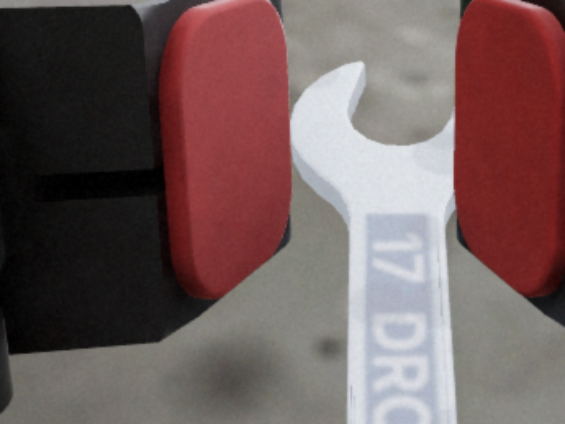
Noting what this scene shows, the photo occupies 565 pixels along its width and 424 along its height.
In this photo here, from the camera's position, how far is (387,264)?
0.522 feet

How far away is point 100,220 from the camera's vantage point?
125mm

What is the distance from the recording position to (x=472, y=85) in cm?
14.0

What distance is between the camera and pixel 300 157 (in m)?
0.176

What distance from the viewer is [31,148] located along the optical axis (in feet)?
0.399

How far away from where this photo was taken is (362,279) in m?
0.158

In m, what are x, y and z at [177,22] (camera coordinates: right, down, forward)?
(-0.011, -0.021, 0.125)

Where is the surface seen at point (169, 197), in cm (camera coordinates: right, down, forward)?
(-1.2, -0.2, 12.6)

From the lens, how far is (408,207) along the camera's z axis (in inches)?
6.56

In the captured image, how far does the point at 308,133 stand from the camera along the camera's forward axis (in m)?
0.179

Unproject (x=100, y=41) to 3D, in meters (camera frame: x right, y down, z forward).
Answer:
(-0.018, -0.017, 0.119)

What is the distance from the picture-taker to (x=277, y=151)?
14.7 centimetres
